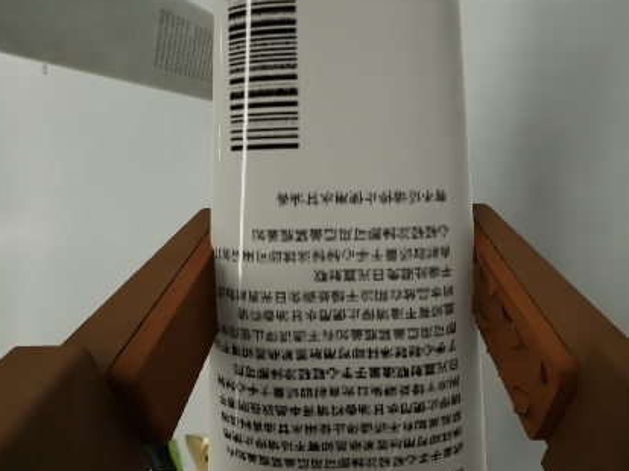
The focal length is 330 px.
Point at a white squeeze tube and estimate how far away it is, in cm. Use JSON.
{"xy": [319, 31], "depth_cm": 4.4}
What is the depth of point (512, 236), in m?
0.053
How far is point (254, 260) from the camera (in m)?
0.048
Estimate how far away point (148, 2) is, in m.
0.116
